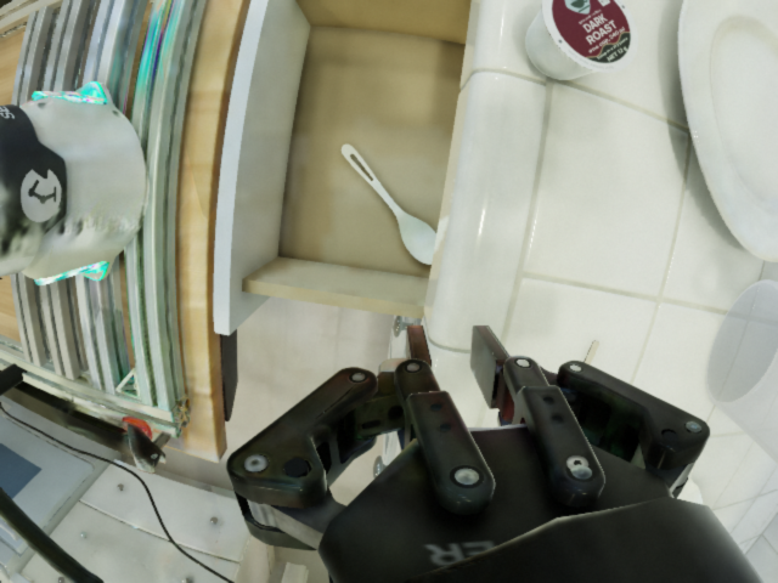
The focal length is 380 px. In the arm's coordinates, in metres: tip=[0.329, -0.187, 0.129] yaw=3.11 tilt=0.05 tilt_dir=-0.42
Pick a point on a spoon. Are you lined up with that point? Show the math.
Spoon: at (413, 228)
Spot straight below the gripper: (436, 314)
Error right in the image ≈ -0.007 m
Error up in the image ≈ 0.027 m
Image right, in the arm's axes = (cos(yaw), sin(yaw)) = (cos(3.11), sin(3.11)) = (-1.000, 0.032)
Image up, in the arm's axes = (-sin(yaw), cos(yaw)) = (-0.032, -1.000)
Move = error right × image right + error up × image up = -0.007 × (-1.000, 0.032) + 0.027 × (-0.032, -1.000) = (0.006, -0.027) m
New position = tip + move = (0.329, -0.187) + (0.006, -0.027) = (0.335, -0.214) m
Length of the move = √(0.006² + (-0.027)²) = 0.028 m
Lined up (within 0.02 m)? 0.028 ≥ 0.02, so no
